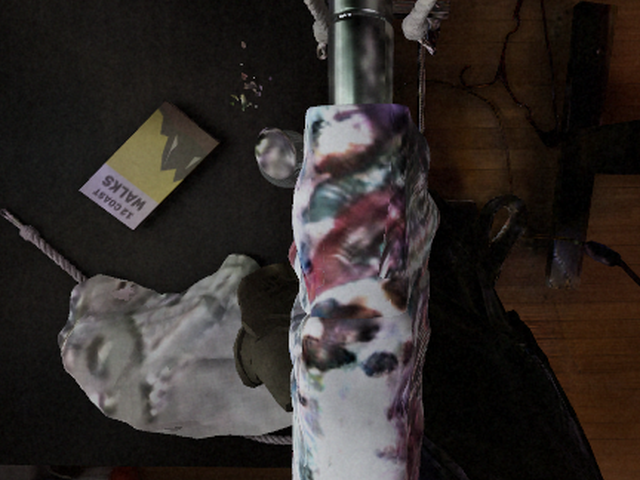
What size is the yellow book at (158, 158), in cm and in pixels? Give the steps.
Physical size ≈ 17.7 cm
Edge pixels: (108, 211), (195, 121)
Apparent size = √((195 - 108)² + (211 - 121)²) = 125 px
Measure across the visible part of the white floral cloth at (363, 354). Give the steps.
Physical size ≈ 5.8 cm
Edge pixels: (289, 350), (424, 359)
Apparent size = √((424 - 289)² + (359 - 350)²) = 135 px
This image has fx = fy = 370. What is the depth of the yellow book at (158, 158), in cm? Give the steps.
Distance = focal length · physical size / apparent size = 370 · 17.7 / 125 = 52.4 cm
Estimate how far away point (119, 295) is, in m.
0.532
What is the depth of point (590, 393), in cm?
106.8
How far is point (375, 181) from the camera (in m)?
0.115
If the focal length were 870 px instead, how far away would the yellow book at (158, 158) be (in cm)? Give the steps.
Distance = focal length · physical size / apparent size = 870 · 17.7 / 125 = 123.2 cm
